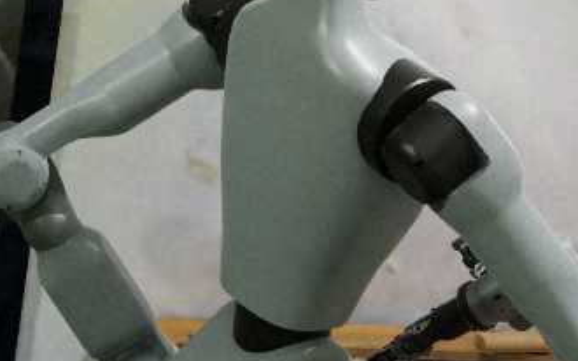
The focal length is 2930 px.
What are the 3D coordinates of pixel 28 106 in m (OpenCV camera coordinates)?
(-0.349, -0.100, 3.934)

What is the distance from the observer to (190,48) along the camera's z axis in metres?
3.675

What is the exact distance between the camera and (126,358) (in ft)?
12.736

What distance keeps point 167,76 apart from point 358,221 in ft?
1.151

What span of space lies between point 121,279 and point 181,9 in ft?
1.208

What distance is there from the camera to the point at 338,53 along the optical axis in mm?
3441

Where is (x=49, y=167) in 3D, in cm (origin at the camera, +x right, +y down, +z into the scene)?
(-30.8, -1.7, 378.1)

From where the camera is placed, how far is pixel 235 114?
3582 millimetres

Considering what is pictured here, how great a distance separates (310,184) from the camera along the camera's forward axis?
3488 millimetres

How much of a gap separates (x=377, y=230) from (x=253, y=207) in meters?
0.158

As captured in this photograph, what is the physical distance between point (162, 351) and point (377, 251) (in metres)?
0.435

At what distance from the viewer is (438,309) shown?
12.661 ft

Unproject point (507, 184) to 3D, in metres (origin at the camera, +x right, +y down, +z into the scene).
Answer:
(0.251, 0.005, 3.391)

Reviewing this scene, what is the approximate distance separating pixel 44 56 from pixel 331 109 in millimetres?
607

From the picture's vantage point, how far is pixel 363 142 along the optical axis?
11.264 ft

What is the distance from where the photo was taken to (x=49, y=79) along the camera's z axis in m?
3.926

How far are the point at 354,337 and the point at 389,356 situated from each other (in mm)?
256

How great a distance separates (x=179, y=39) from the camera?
368.1 cm
